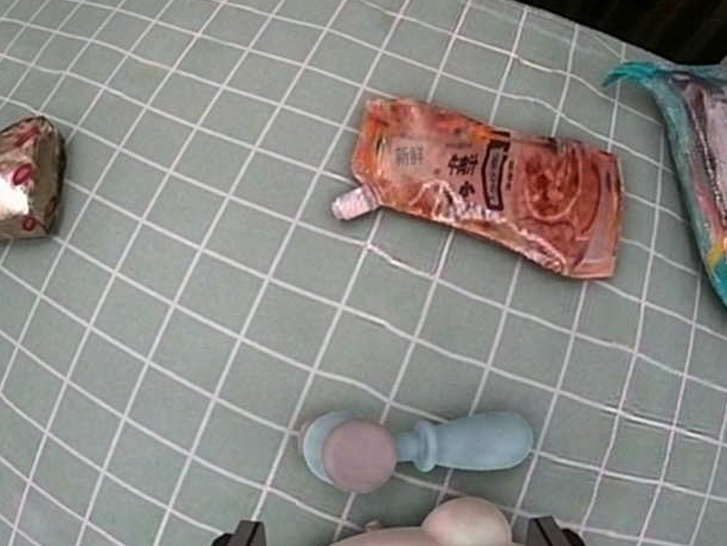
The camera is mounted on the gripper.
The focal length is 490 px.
Work out how far the spot at (55,181) is from the camera's viewpoint.
(1) 29.0 cm
(2) 56.0 cm
1
For the log: distance between the teal snack bag at (708,133) and the reddish orange spouted pouch at (474,187)?
(1) 20.0 cm
(2) 10.7 cm
1
Please report the distance between the lens and the teal snack bag at (708,133).
(1) 29.6 cm
(2) 19.2 cm
(3) 45.4 cm
1
Which is closest to the camera between the reddish orange spouted pouch at (474,187) and the blue toy hammer at (372,449)?
(1) the reddish orange spouted pouch
(2) the blue toy hammer
2
Estimate how far from the lens the spot at (94,14) is.
(1) 34.4 cm
(2) 11.3 cm
(3) 60.1 cm
(4) 19.7 cm
1
